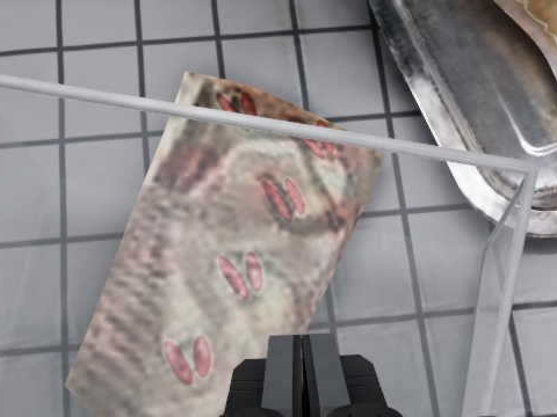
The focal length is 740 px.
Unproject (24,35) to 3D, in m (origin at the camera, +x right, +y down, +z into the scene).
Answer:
(-0.123, -0.084, 0.357)

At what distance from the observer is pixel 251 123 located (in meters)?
0.25

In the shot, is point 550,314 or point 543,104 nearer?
point 550,314

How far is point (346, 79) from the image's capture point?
354mm

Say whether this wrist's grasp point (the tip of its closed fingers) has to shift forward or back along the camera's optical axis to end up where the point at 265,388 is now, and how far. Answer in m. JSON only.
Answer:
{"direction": "back", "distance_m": 0.024}

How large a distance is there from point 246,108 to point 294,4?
0.07 m

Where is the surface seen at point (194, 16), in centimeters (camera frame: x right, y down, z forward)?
(-4.1, -9.4, 36.2)

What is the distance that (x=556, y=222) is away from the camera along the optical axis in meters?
0.32

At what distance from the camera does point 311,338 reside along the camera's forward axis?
15.0cm

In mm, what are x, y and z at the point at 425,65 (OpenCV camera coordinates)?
(67, -65, 337)

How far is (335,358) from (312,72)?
9.24 inches

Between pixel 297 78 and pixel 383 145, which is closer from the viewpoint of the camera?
pixel 383 145

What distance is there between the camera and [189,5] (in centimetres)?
36.4

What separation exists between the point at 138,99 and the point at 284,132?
50 mm

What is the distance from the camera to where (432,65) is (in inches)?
13.64

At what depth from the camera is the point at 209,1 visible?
36.5 centimetres

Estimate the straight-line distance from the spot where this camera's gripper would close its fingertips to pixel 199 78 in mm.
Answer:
204

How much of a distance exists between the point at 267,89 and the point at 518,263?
154 millimetres

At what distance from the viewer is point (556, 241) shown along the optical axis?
0.33 meters

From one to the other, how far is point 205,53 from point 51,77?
0.07 metres

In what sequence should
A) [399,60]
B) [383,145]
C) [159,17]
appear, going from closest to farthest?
[383,145], [399,60], [159,17]

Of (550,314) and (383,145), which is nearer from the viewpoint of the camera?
(383,145)

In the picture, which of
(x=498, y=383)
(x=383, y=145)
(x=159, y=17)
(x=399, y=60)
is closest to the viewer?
(x=383, y=145)

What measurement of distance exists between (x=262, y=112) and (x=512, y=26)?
132 mm

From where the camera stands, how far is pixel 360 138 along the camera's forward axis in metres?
0.24

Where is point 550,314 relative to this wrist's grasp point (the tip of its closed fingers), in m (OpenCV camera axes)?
(0.113, 0.009, 0.171)

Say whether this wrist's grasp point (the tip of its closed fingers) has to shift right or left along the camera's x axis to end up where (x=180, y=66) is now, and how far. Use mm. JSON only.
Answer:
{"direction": "left", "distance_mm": 52}
